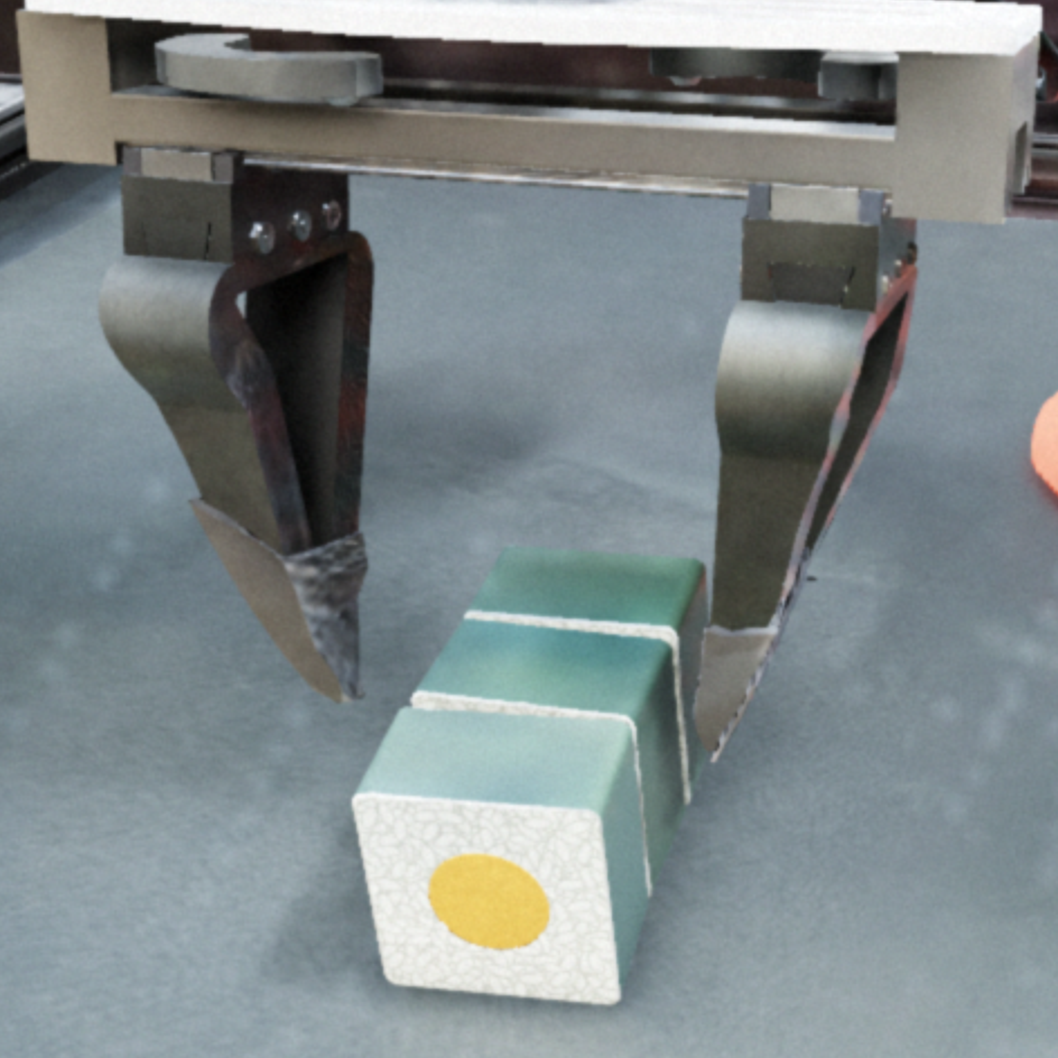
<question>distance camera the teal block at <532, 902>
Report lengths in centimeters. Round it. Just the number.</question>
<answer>28</answer>
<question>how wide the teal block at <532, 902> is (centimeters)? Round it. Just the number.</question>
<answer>4</answer>
